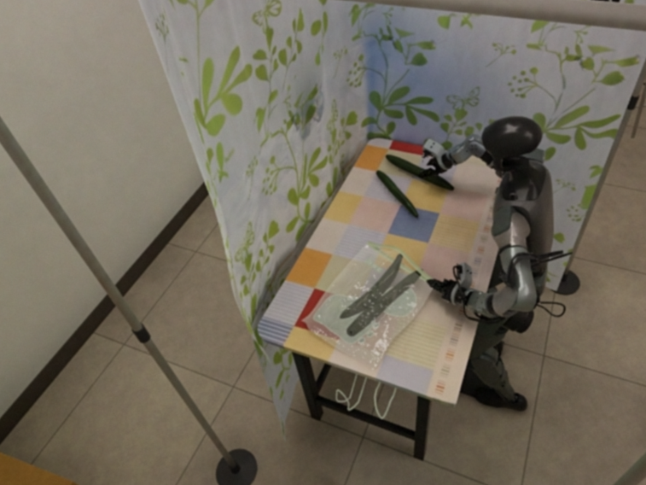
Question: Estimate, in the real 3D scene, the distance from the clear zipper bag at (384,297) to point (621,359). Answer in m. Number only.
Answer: 1.29

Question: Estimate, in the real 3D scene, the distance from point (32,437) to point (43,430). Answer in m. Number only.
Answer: 0.05

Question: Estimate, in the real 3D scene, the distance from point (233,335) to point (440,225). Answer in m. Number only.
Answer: 1.17

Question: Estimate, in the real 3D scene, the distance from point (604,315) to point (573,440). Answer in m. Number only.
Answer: 0.62

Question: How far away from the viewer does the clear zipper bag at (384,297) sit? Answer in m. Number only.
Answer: 1.47

